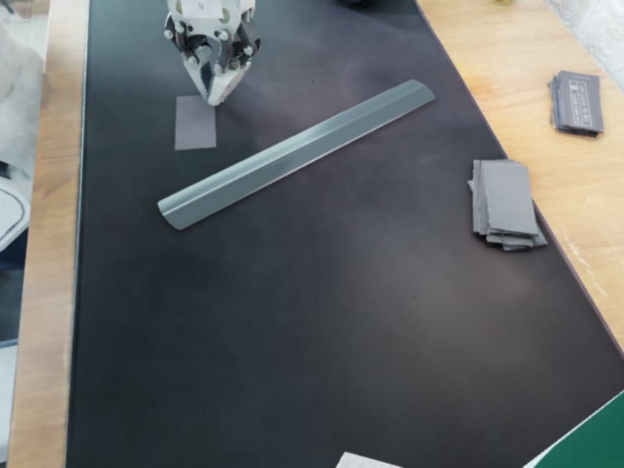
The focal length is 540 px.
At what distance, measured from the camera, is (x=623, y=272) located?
450mm

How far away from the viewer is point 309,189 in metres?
0.496

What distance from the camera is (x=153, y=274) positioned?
17.36 inches

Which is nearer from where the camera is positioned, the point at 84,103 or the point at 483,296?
the point at 483,296

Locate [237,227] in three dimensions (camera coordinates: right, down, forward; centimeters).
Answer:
(-6.4, -0.5, 46.9)

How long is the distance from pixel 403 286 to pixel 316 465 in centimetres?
15.3

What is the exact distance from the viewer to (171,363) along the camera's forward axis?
39.6 centimetres

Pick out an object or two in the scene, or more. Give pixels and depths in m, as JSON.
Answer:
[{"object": "grey ruler", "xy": [320, 140], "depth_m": 0.530}, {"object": "grey rectangular sheet", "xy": [192, 114], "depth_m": 0.551}]

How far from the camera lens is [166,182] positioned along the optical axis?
0.499 m

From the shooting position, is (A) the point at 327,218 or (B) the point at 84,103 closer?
(A) the point at 327,218

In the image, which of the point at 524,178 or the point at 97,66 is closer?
the point at 524,178

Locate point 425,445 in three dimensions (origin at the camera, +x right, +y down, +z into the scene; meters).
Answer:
(0.076, 0.143, 0.363)

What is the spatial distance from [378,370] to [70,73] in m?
0.456

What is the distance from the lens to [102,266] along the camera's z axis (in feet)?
1.458

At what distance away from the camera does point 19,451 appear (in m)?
0.362

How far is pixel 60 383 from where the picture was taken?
389 millimetres

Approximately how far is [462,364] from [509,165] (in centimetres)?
20.7

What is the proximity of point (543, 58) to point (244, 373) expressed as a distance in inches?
19.64
